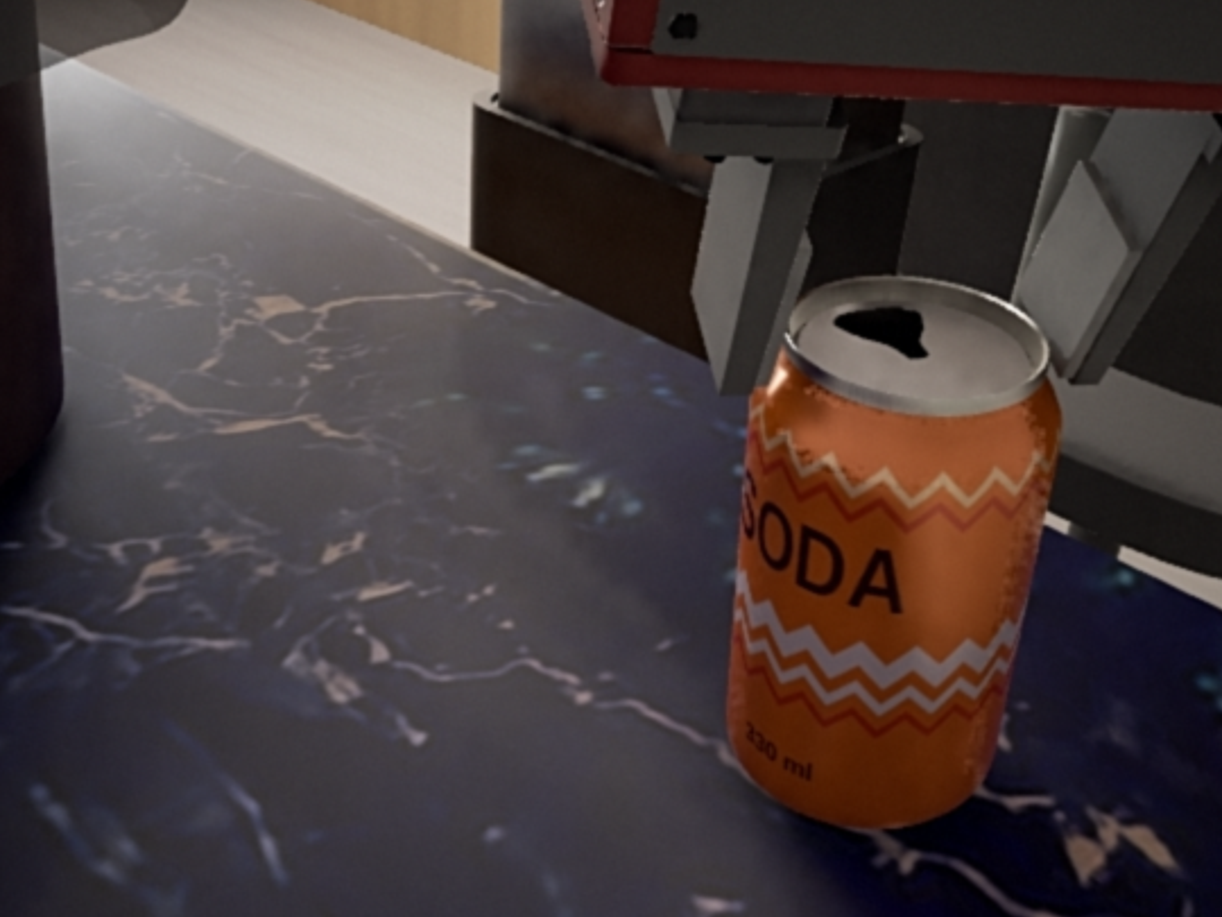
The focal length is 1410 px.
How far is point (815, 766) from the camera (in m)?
0.31
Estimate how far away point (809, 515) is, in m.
0.28
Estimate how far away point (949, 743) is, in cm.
30.8
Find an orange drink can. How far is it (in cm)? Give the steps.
Pixel: (865, 637)
Endpoints: (874, 828), (915, 278)
Apparent span = √((915 - 874)² + (828 - 278)²) = 552 px
Real span ≈ 12.3 cm
Depth = focal length × real span / apparent span = 1410 × 12.3 / 552 = 31.4 cm
